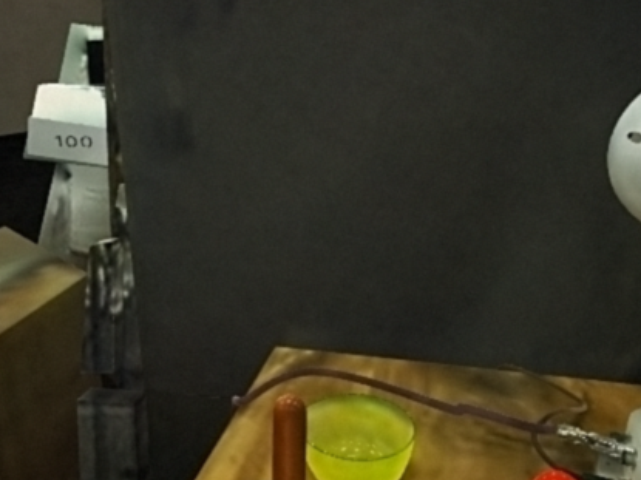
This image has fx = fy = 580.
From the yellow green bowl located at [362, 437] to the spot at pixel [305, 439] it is 445 mm.
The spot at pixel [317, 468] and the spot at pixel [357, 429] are 93 mm apart.
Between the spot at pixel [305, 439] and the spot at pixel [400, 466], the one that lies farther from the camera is the spot at pixel [400, 466].
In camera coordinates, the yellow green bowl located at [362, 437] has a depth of 622 mm.
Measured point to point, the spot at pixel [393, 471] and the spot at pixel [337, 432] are 101 mm apart.
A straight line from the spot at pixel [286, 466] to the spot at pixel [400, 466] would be 374 mm long.
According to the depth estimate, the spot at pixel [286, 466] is 201 mm from the camera.
